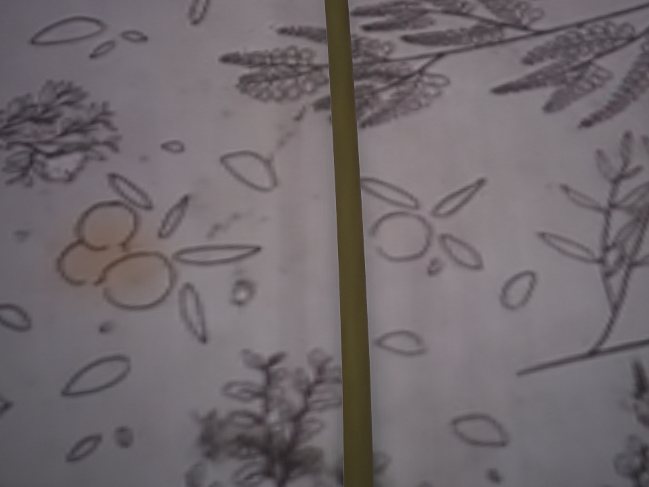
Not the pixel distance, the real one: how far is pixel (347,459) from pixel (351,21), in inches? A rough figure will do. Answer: 3 inches
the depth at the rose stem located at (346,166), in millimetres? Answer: 110 millimetres
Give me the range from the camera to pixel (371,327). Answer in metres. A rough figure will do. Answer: 0.13 metres
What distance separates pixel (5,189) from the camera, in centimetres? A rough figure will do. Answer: 14 centimetres
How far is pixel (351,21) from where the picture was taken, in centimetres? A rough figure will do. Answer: 15 centimetres
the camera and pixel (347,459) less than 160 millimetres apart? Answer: Yes
